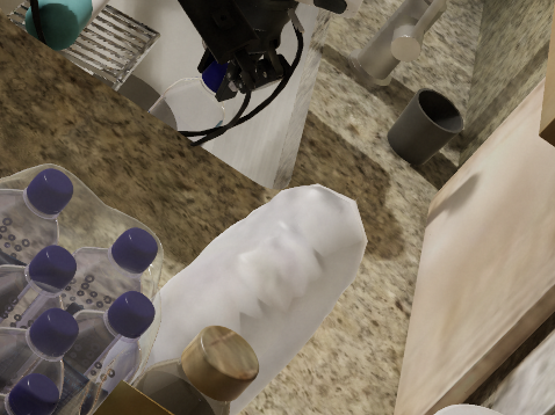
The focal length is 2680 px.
I'm wondering whether the dark grey container located at (x=429, y=136) is less wide than 0.083 m. Yes.
Say how far the dish rack located at (x=128, y=67) is from the dark grey container located at (x=429, y=136). 0.31 m.
Okay, and how long is the dark grey container located at (x=429, y=136)? 0.08 m.
The dish rack is how far from the camera? 2.51 m.
